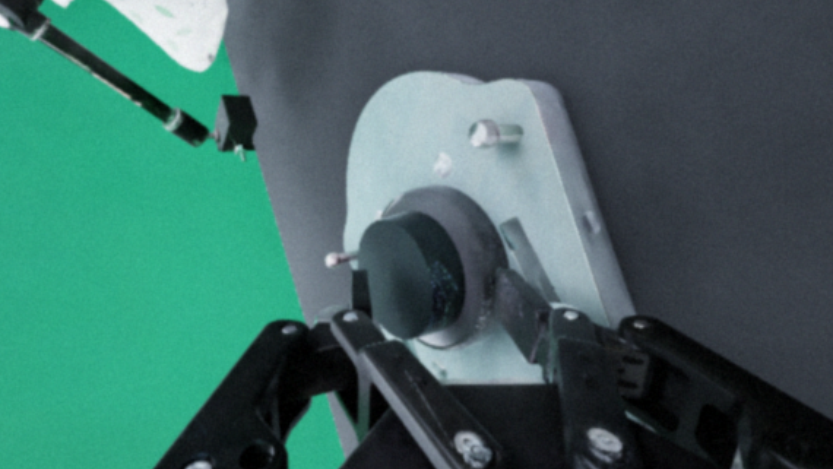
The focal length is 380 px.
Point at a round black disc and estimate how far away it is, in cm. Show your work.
Location: (452, 307)
Edges: (410, 190), (460, 349)
Span in pixels = √((460 - 410)² + (349 - 190)²) = 167 px
Physical span ≈ 8.3 cm
Depth = focal length · physical span / span in pixels = 380 · 8.3 / 167 = 18.9 cm
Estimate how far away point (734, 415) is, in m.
0.089
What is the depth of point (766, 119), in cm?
11.9
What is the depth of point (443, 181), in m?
0.205
